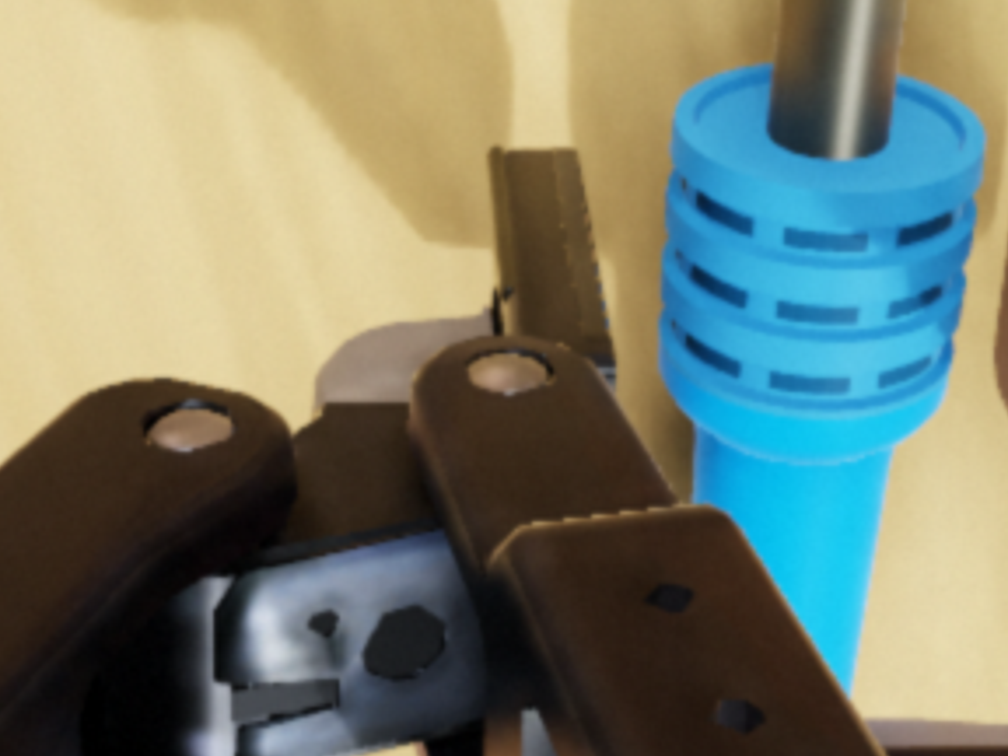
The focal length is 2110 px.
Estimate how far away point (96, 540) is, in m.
0.107
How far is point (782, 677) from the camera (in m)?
0.091
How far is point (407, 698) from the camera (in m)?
0.124
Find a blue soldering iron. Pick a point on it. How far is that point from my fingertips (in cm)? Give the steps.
Where the fingertips would meet: at (788, 257), depth ≈ 17.1 cm
Blue soldering iron: at (768, 267), depth ≈ 15.6 cm
Forward = object depth - fingertip depth = 15.6 - 17.1 = -1.5 cm
Right of the fingertips ≈ -0.3 cm
Down from the fingertips ≈ 0.2 cm
Straight-line distance = sqrt(forward^2 + right^2 + down^2) = sqrt((-1.5)^2 + (-0.3)^2 + 0.2^2) = 1.5 cm
